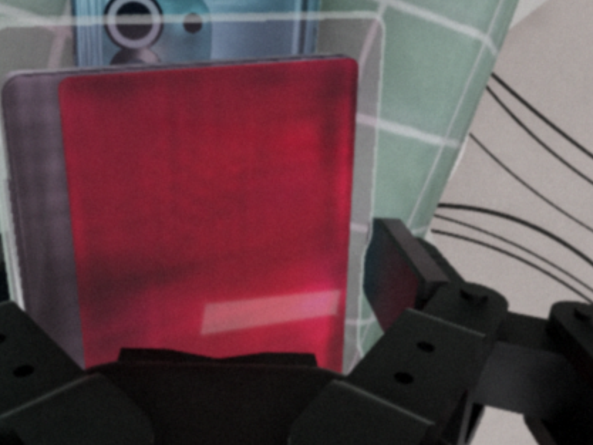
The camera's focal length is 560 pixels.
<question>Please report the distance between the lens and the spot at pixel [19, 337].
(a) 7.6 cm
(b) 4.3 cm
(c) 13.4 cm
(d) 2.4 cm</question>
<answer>(a) 7.6 cm</answer>
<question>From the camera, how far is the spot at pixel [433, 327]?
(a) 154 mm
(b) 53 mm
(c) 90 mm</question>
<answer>(c) 90 mm</answer>
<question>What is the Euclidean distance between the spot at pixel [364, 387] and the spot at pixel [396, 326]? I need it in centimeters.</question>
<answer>1.7 cm</answer>
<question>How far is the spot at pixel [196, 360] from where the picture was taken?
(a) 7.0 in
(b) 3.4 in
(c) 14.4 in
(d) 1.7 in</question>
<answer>(b) 3.4 in</answer>
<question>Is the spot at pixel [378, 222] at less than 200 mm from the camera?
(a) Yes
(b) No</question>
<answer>(a) Yes</answer>
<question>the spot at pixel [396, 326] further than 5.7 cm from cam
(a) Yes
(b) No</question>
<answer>(a) Yes</answer>
